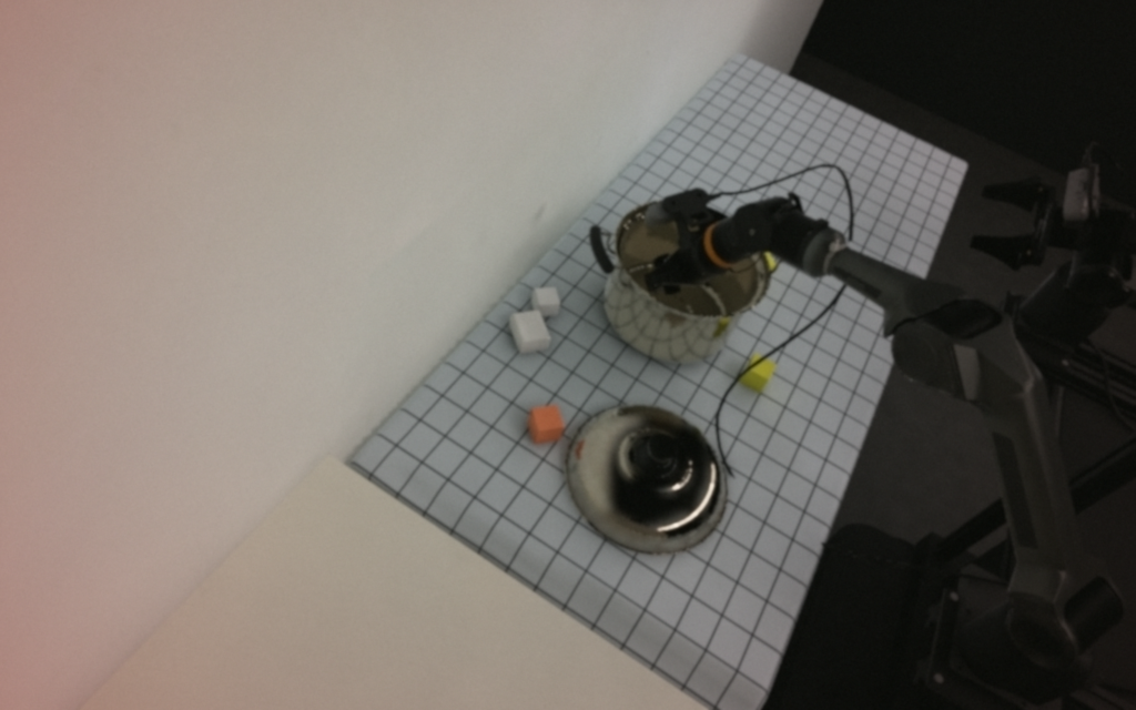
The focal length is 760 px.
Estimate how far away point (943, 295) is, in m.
0.743
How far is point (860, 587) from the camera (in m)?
1.539
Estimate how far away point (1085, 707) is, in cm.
83.6
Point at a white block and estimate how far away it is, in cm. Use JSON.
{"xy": [538, 340], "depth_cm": 101.8}
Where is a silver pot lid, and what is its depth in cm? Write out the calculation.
Pixel: (648, 450)
Edge pixels: (565, 479), (726, 479)
Size in pixels = 726 - 565 = 161 px
True size: about 19.8 cm
Depth = focal length * true size / size in pixels = 760 * 19.8 / 161 = 93.5 cm
